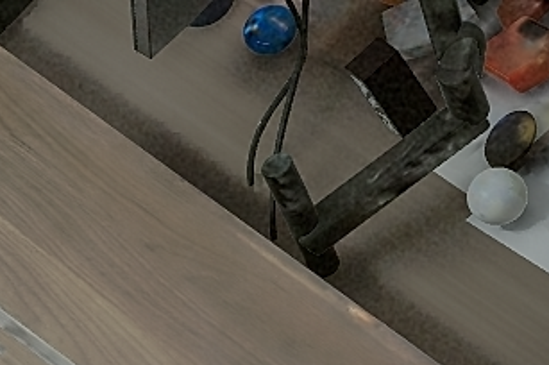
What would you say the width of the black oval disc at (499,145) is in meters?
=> 0.08
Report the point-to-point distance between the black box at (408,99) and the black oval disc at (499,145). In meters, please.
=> 0.13
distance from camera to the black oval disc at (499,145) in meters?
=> 3.83
